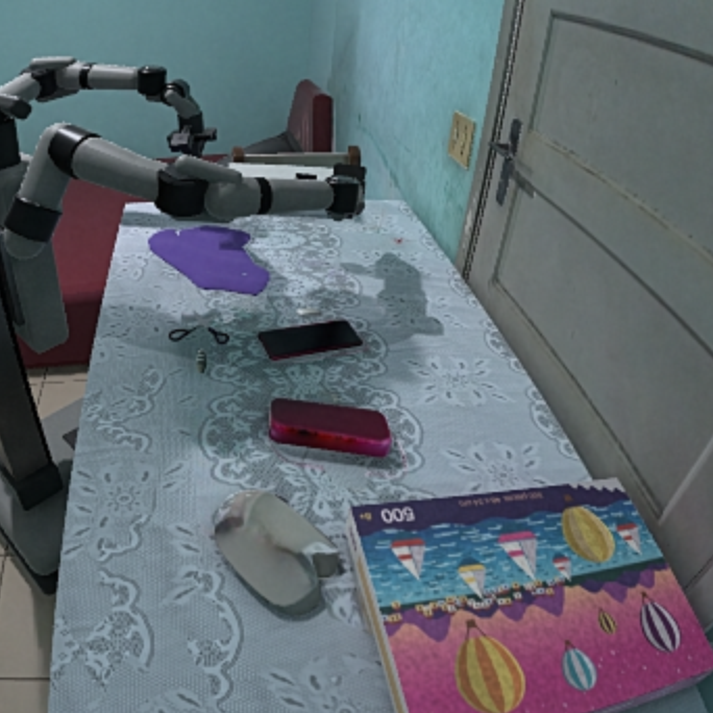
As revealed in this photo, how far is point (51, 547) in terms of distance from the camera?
1234 millimetres

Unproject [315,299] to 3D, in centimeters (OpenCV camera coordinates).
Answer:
(-7.8, -11.2, 115.6)

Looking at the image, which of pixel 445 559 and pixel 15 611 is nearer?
pixel 445 559

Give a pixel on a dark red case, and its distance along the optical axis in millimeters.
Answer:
(317, 424), 813 millimeters

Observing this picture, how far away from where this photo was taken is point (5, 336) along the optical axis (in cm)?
109.3

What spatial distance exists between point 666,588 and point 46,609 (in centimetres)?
139.4

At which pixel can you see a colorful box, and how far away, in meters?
[515, 626], 0.580 meters

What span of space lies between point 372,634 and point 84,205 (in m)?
2.438

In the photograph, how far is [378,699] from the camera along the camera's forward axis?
0.541 meters

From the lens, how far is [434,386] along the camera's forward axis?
97.9 centimetres

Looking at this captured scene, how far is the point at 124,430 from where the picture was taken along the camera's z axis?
0.805 meters

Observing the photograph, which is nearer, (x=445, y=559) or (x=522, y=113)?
(x=445, y=559)

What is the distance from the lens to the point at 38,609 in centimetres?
126.6

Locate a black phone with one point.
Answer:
(282, 345)

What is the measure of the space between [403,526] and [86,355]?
1688 mm

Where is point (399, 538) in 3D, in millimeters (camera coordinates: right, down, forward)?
(51, 207, 657)

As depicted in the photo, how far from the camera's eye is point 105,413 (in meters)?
0.827

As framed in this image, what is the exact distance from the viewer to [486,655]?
0.549 meters

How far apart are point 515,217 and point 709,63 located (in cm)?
54.6

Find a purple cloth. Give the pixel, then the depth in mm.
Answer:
(232, 267), 1204 mm

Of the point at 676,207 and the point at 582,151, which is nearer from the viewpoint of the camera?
the point at 676,207
